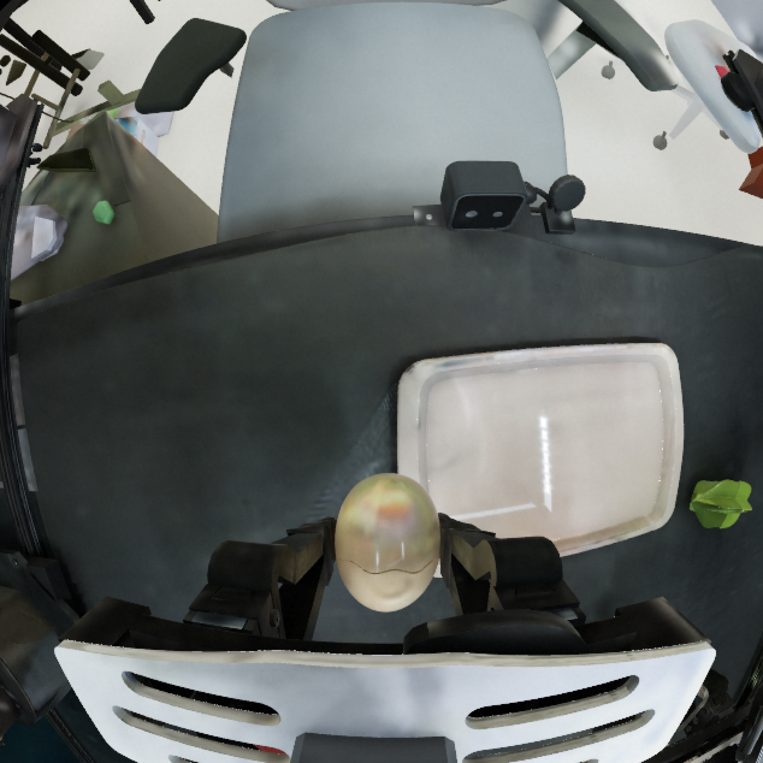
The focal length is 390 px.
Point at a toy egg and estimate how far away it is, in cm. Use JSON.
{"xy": [404, 540], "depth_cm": 13.3}
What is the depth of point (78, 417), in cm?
24.0
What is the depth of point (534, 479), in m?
0.253
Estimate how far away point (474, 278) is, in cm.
24.2
